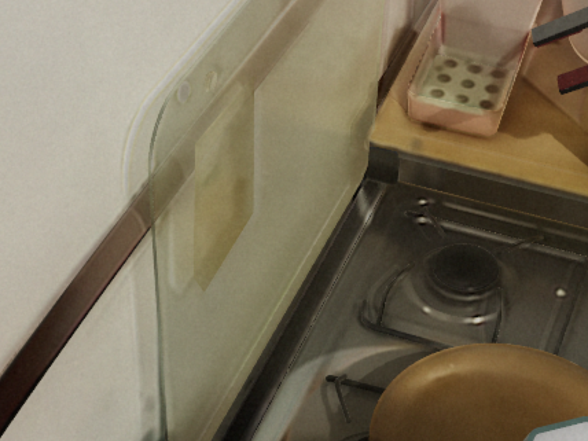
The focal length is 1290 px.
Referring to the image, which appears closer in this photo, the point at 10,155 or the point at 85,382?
the point at 10,155

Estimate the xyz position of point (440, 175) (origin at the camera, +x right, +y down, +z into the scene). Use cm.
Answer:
(22.5, -7.0, 198.1)

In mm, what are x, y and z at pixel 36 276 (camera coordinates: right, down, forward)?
(-154, 34, 779)

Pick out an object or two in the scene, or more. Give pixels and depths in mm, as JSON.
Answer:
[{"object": "wall pipe", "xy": [14, 381], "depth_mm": 754}, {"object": "glass stove lid", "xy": [234, 202], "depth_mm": 993}, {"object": "pink soap dispenser", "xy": [445, 74], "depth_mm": 1422}]

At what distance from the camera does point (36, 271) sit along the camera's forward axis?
2.549 ft

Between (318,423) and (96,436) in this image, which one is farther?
(318,423)

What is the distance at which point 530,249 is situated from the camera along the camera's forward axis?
1.346m

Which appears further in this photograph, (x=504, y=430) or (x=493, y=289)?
(x=493, y=289)

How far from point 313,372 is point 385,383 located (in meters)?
0.068

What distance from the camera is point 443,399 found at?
114.2 cm

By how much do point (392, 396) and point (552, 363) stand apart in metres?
0.154

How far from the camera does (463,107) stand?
135.8cm

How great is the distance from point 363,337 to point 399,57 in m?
0.386

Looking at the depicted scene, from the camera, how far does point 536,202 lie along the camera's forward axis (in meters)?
1.999

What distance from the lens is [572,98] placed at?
56.53 inches

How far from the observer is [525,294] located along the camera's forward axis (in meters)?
1.294

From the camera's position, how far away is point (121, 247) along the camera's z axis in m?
0.848

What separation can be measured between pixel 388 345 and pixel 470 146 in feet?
0.830
